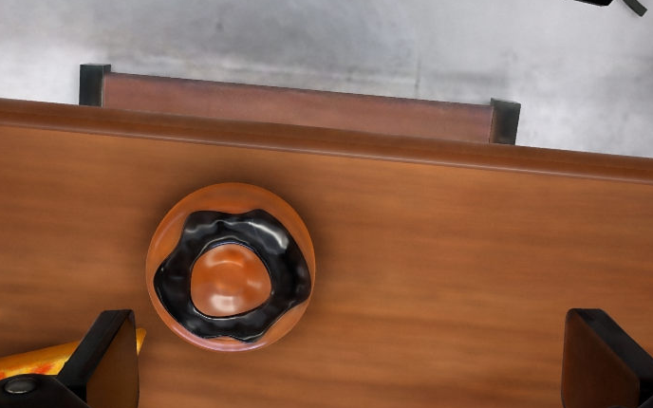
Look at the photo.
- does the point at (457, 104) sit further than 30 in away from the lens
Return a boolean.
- True
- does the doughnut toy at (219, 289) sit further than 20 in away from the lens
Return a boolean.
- False
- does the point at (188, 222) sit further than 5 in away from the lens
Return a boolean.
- True
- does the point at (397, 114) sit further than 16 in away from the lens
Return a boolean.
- True
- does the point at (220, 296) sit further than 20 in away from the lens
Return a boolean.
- False
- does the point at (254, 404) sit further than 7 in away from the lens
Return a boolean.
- True
